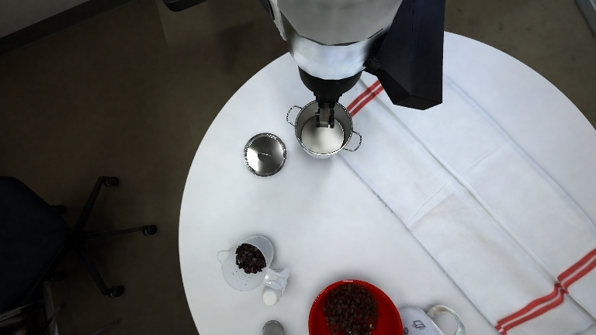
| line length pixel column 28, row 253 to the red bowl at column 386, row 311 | 127.6 cm. |
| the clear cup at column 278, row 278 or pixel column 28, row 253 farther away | Pixel column 28, row 253. |
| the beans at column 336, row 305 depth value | 39.9 cm. |
